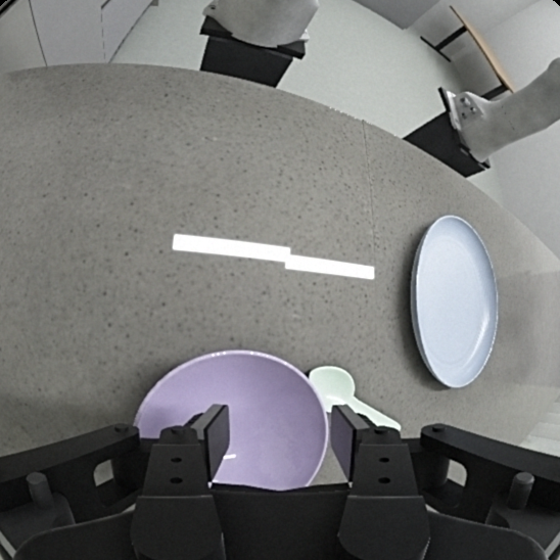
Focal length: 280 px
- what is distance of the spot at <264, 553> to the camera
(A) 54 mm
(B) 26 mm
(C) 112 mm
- B
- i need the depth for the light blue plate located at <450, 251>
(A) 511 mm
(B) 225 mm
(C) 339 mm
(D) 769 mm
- C
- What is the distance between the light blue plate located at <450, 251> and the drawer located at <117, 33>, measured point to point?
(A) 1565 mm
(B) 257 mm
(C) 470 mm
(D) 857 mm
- A
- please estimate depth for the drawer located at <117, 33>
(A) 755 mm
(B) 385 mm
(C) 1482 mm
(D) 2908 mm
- A
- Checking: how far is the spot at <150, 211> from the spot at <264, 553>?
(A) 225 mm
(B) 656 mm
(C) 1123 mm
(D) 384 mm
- A
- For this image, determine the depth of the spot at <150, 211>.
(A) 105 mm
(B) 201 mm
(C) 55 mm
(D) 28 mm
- B
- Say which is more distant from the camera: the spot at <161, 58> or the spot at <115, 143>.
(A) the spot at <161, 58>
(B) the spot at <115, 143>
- A
